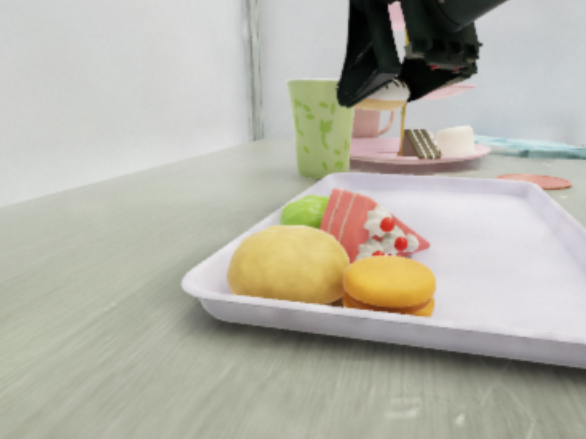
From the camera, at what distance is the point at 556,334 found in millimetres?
134

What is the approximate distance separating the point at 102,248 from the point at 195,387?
17.4 centimetres

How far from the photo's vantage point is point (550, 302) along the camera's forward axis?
0.189 meters

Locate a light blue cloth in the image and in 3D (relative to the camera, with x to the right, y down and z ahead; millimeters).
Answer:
[503, 146], at (367, -127, 710)

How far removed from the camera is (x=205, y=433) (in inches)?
4.94

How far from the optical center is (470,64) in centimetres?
35.8

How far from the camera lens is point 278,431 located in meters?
0.124

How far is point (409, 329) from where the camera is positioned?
15.5 centimetres

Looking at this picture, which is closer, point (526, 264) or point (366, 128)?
point (526, 264)

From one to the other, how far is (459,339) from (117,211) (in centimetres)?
31.8

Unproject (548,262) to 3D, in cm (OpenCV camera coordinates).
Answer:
(15.2, 2.6, 23.6)

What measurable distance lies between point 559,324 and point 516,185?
259 mm

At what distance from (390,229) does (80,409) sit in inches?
6.13

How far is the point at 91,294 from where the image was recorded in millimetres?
222

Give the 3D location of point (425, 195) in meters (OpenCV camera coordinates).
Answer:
(0.132, -0.023, 0.410)

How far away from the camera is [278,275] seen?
0.179 metres

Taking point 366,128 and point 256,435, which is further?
point 366,128

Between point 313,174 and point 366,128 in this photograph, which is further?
point 366,128
